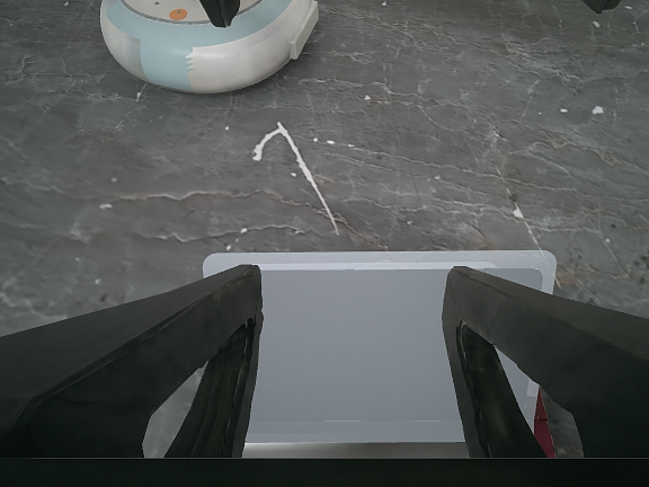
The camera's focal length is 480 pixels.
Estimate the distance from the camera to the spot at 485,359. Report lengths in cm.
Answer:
9.5 centimeters
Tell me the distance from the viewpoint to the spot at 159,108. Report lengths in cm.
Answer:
24.2 centimeters
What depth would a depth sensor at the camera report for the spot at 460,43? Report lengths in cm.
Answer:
25.9 centimeters
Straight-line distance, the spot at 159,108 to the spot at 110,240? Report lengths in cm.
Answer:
7.7 centimeters
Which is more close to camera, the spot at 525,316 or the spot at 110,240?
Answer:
the spot at 525,316
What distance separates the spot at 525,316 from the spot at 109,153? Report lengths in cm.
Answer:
21.4 centimeters
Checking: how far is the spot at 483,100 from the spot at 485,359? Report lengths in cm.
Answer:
17.6 centimeters
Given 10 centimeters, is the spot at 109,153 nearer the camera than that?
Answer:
no
